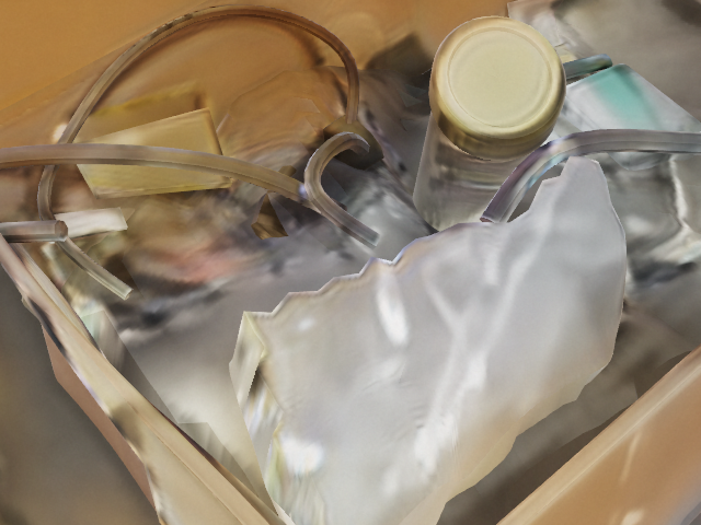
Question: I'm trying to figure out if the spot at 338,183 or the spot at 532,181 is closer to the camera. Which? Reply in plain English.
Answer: Closer: the spot at 532,181

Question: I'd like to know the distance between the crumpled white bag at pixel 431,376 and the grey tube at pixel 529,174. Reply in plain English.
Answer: About 8 cm.

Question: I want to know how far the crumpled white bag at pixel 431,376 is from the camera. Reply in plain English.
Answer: Somewhere near 38 cm.

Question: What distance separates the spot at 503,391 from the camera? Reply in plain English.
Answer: Depth: 41 cm.

